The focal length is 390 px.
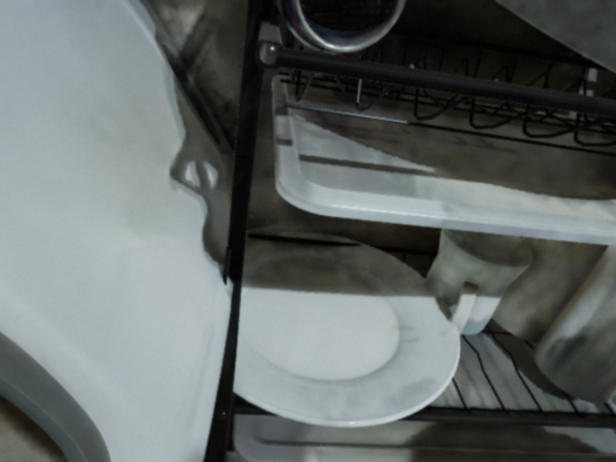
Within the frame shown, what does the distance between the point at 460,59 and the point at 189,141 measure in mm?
292

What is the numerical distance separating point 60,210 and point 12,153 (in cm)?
2.8

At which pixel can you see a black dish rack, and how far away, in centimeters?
[472,147], 31.5 centimeters

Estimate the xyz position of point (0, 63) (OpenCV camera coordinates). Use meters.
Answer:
(-0.130, -0.071, 0.158)

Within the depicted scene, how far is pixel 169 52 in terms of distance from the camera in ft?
1.183

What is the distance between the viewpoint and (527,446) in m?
0.355

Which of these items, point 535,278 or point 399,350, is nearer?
point 399,350

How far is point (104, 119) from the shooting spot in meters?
0.216

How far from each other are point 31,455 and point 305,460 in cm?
22.8

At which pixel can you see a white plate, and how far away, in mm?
(370, 323), 403 mm

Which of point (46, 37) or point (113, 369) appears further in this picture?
point (46, 37)

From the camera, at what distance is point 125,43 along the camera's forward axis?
275 millimetres

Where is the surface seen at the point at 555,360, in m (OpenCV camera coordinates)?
(0.244, 0.129, 0.393)

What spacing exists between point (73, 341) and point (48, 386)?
0.062 ft

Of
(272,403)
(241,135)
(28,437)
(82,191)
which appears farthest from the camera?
(28,437)

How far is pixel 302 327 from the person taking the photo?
1.261ft

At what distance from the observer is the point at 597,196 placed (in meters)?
0.267

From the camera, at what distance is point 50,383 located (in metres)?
0.130

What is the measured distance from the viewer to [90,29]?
23.6 centimetres
